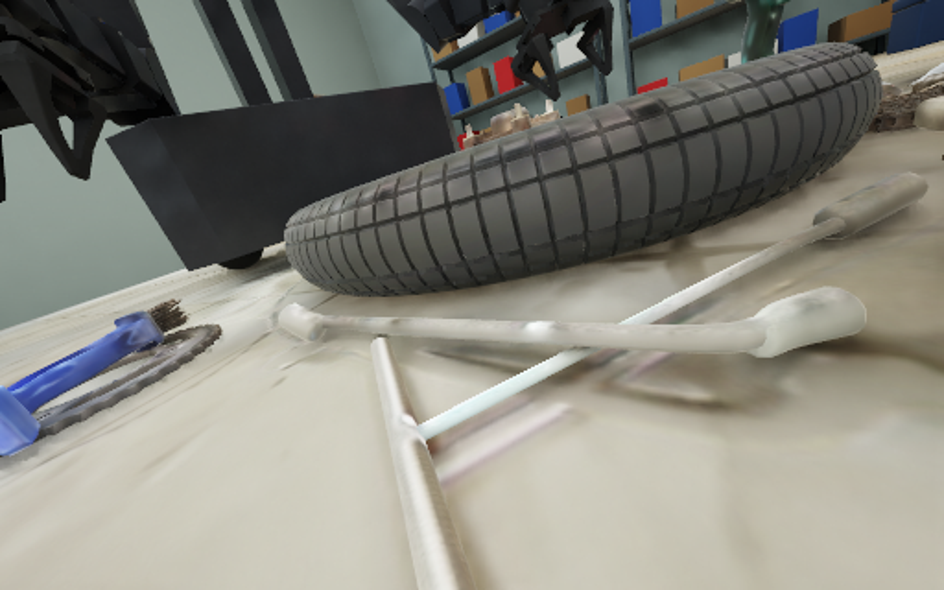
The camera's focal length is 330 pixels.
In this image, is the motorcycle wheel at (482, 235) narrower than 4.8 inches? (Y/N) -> Y
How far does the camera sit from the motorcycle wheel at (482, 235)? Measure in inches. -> ~6.7 inches
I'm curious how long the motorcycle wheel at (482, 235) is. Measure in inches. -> ~14.8 inches
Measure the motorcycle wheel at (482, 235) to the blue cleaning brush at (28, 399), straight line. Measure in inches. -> ~11.2 inches
